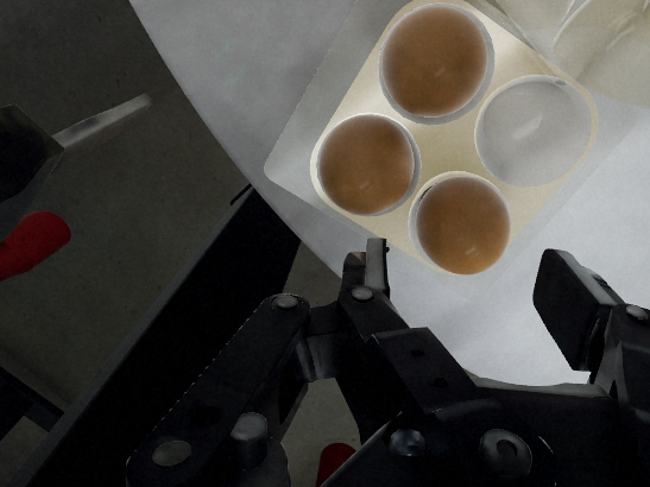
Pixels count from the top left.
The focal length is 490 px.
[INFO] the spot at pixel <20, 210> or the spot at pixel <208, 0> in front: spot at pixel <20, 210>
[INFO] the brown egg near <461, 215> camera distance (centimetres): 20.0
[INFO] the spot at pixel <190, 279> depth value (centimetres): 31.2
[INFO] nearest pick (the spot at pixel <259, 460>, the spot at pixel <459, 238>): spot at pixel <259, 460>
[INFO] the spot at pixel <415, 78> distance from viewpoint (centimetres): 17.5
